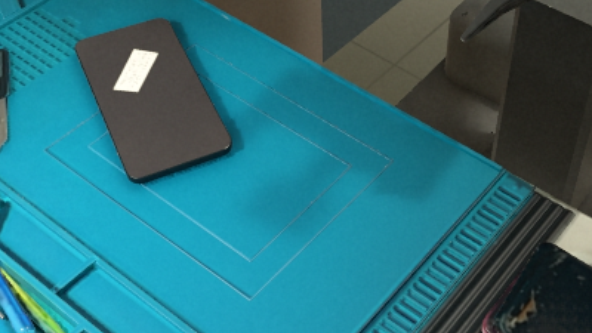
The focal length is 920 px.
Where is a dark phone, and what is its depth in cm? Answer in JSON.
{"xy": [159, 82], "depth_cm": 68.8}
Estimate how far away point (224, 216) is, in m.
0.614
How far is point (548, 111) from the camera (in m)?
1.114
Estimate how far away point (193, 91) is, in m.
0.683
